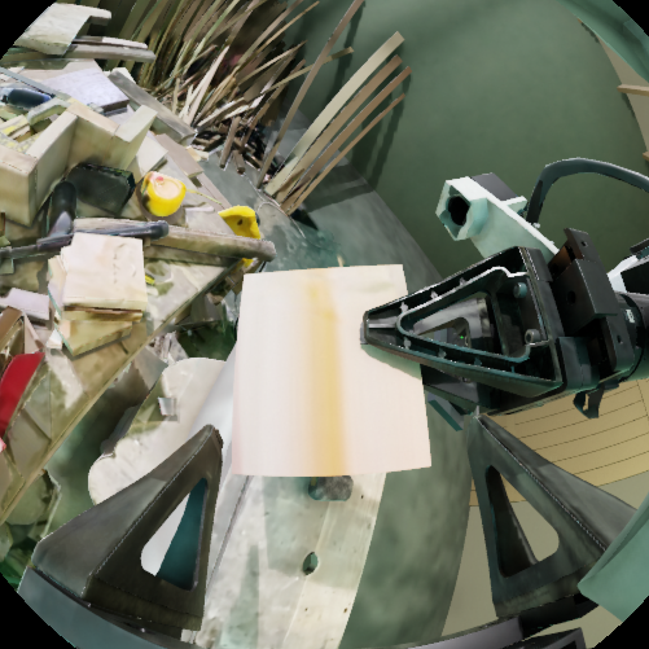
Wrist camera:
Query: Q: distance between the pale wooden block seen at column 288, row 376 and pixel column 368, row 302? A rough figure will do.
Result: approx. 0.04 metres
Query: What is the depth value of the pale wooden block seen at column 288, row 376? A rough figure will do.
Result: approx. 0.11 metres
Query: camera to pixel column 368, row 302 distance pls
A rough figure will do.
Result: approx. 0.12 metres
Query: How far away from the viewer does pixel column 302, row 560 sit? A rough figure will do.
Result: approx. 0.16 metres
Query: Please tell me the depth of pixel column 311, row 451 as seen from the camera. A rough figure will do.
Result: approx. 0.10 metres
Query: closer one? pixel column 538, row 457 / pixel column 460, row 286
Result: pixel column 538, row 457
